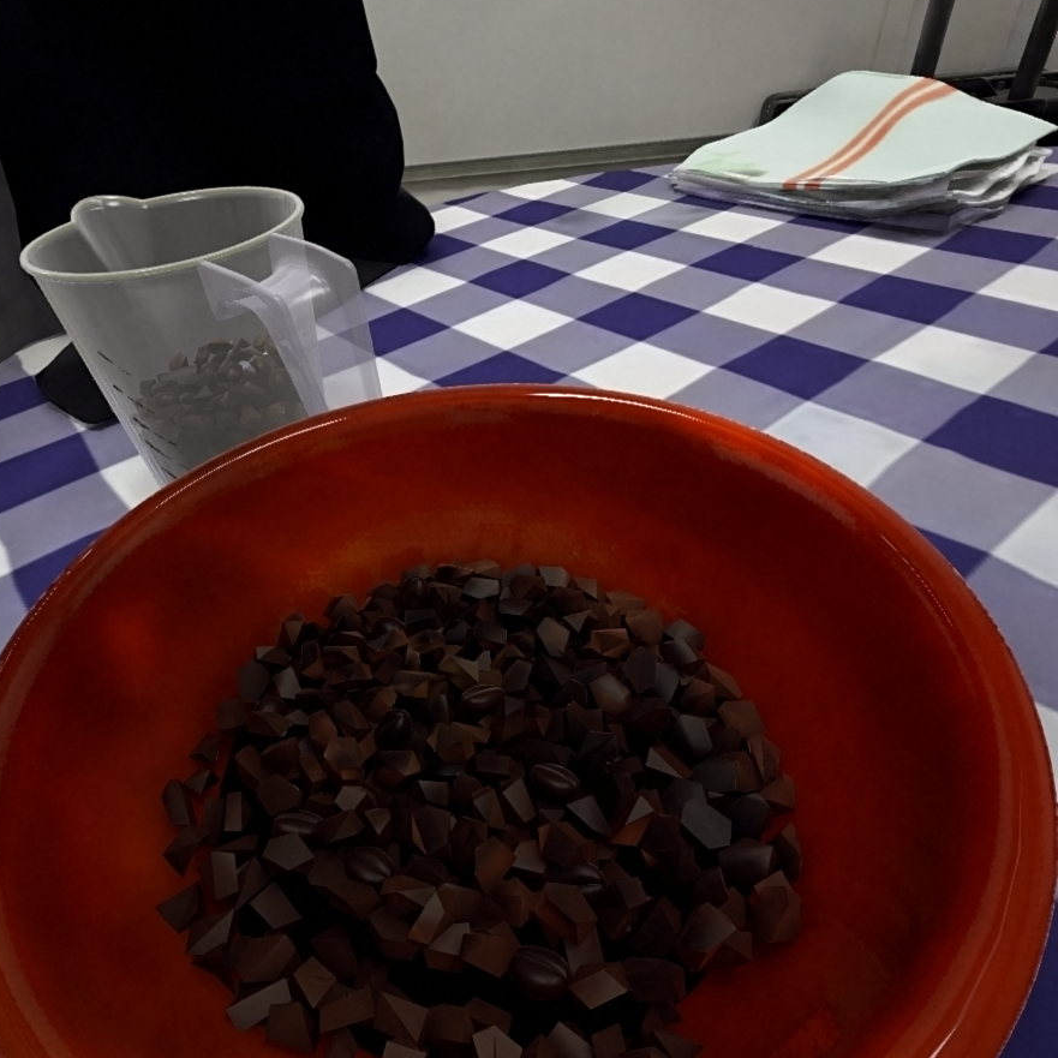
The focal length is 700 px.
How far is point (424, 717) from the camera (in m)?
0.146
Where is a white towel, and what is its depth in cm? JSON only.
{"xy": [866, 160], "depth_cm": 40.6}
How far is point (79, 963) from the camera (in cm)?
9.3
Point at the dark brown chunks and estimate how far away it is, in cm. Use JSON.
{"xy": [494, 849], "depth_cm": 11.9}
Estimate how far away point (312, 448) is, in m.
0.173
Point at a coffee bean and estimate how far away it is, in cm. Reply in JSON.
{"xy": [543, 966], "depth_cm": 10.7}
